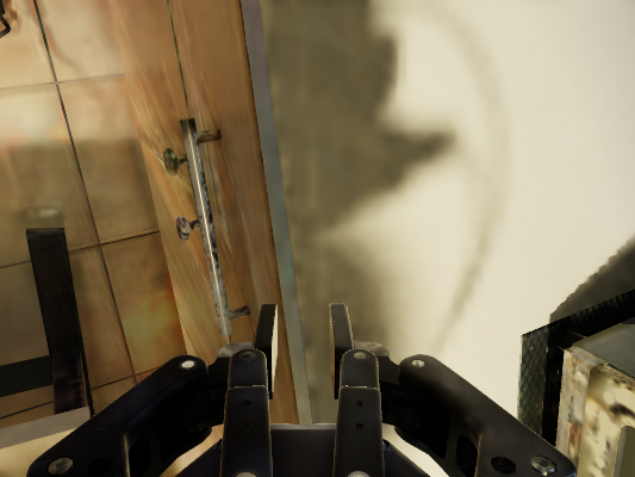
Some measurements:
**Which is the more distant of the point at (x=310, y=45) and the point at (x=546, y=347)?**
the point at (x=546, y=347)

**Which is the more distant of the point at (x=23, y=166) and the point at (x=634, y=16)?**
the point at (x=23, y=166)

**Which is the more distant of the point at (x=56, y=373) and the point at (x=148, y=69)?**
the point at (x=56, y=373)

